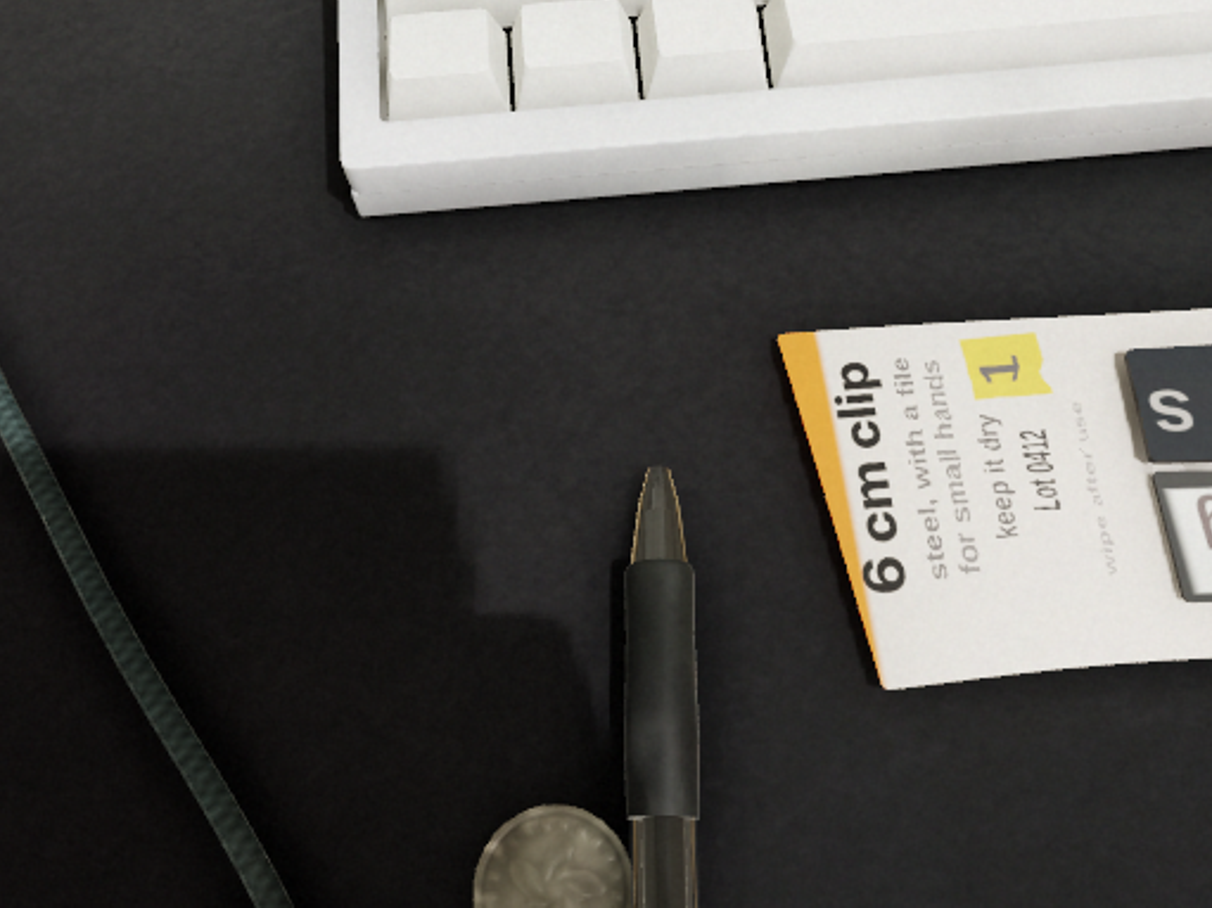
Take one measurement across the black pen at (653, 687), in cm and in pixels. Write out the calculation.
Real span ≈ 1.1 cm
Edge pixels: (626, 687), (696, 687)
Span in pixels = 696 − 626 = 70 px
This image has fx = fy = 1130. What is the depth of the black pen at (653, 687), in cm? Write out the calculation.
Distance from the camera = focal length × real span / span in pixels = 1130 × 1.1 / 70 = 17.8 cm
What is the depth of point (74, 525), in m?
0.190
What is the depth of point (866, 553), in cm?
18.3
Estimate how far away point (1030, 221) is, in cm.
21.3
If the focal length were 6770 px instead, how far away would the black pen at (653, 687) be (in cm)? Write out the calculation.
Distance from the camera = focal length × real span / span in pixels = 6770 × 1.1 / 70 = 106.4 cm
